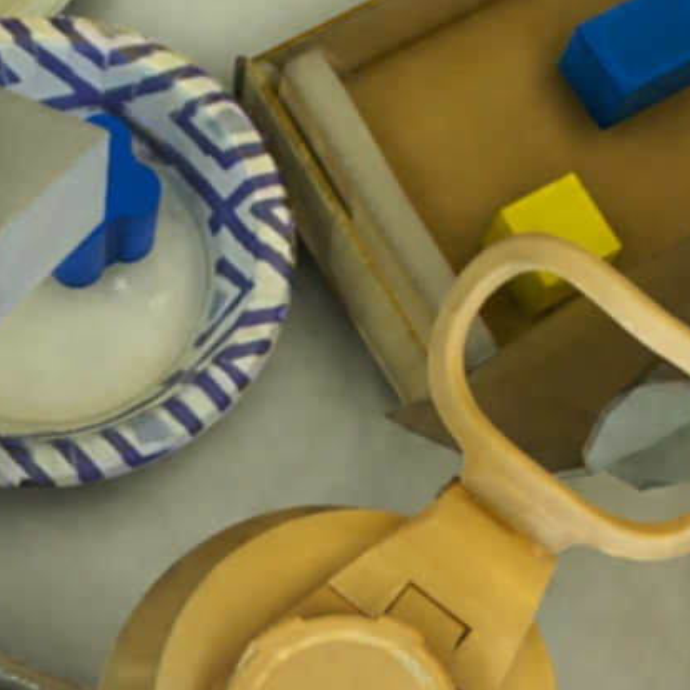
| 3D dist the long blue block at pixel (x=660, y=42) to point (x=154, y=277) (mm) | 186 |
| real distance point (x=114, y=655) to point (x=260, y=494) (mm) | 214 |
| point (x=154, y=277) camera depth (mm) | 558 |
